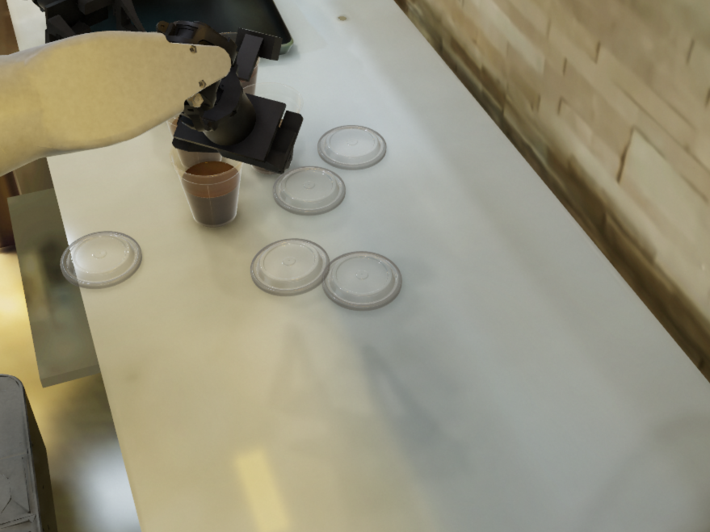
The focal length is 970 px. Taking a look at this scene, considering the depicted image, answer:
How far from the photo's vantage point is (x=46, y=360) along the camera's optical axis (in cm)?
120.6

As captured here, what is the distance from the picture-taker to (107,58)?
0.784 m

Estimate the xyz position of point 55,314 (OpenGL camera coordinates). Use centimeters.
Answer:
(-38.6, -6.2, -126.1)

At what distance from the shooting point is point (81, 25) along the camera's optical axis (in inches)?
55.77

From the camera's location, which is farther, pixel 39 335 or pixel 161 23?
pixel 39 335

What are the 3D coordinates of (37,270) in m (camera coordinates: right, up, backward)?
(-0.427, -0.006, -1.317)

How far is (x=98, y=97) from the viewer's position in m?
0.781

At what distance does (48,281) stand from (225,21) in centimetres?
52.2

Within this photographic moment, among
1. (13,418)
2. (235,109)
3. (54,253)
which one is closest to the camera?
(235,109)

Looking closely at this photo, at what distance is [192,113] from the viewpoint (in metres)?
0.887

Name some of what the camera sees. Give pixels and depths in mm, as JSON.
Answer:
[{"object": "clear plastic lid", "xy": [292, 278], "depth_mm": 1118}]

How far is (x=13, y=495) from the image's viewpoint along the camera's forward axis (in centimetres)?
156.1

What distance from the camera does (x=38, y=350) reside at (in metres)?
1.217

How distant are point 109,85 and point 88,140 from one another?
0.048 metres

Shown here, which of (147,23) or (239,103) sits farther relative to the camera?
(147,23)

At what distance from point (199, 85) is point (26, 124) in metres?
0.154

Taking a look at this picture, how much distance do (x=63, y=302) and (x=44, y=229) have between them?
151 mm

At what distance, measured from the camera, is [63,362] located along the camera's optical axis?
1204mm
